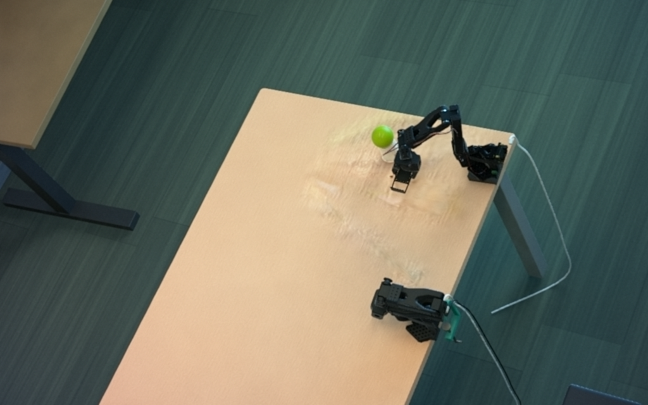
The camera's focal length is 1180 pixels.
Input: Quick one: depth of the spot at pixel x=224, y=259?
Output: It's about 333 centimeters away.
Input: Would you say the spot at pixel x=23, y=396 or the spot at pixel x=216, y=212 is farther from the camera?
Output: That would be the spot at pixel x=23, y=396.
Input: Which sits further from the lens, the spot at pixel x=647, y=28 or the spot at pixel x=173, y=86?
Output: The farther one is the spot at pixel x=173, y=86.
Input: is the camera less than 1000 centimeters away from the spot at pixel x=133, y=93
Output: Yes
Input: How much distance separates the camera from the spot at pixel x=209, y=90?
Output: It's 469 centimeters away.
